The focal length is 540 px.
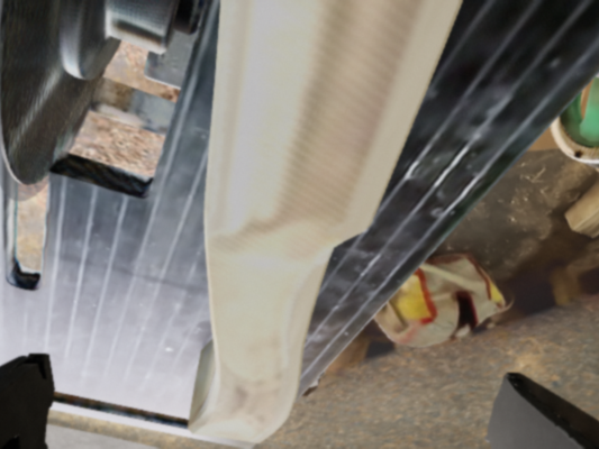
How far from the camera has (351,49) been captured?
0.115 m

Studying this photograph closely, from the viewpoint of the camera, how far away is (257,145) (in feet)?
0.441

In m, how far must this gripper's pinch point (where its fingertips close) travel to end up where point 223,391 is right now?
0.148

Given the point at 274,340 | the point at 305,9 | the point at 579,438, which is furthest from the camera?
the point at 274,340

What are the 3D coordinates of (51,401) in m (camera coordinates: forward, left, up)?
(0.097, 0.046, -0.033)

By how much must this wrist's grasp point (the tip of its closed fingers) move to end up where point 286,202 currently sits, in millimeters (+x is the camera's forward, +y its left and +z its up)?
(51, -2, 37)

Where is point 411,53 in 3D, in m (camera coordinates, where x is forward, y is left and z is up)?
(0.115, -0.024, 0.036)

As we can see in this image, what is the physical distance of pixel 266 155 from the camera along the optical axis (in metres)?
0.137

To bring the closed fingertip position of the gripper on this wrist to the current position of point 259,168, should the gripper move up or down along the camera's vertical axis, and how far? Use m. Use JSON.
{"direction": "up", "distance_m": 0.045}

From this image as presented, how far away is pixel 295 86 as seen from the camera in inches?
4.80

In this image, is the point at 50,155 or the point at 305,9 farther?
the point at 50,155

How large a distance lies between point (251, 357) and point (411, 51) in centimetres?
14.0

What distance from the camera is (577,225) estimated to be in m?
1.424

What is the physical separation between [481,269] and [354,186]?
155.5cm

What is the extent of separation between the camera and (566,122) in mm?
492

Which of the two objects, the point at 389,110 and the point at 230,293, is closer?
the point at 389,110

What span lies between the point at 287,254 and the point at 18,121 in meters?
0.098

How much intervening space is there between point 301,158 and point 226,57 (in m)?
0.033

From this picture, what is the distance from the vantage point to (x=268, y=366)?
21.7 cm

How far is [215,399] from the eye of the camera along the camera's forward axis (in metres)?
0.245

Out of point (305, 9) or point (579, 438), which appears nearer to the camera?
point (579, 438)

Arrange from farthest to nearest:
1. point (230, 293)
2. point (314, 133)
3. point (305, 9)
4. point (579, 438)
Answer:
point (230, 293)
point (314, 133)
point (305, 9)
point (579, 438)

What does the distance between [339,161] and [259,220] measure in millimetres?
32

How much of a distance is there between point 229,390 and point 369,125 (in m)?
0.151

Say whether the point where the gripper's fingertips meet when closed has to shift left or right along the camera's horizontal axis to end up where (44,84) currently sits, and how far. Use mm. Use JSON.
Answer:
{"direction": "left", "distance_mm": 85}

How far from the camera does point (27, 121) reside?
181 millimetres

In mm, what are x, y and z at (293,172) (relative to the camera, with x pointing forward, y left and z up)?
(141, 2, 14)
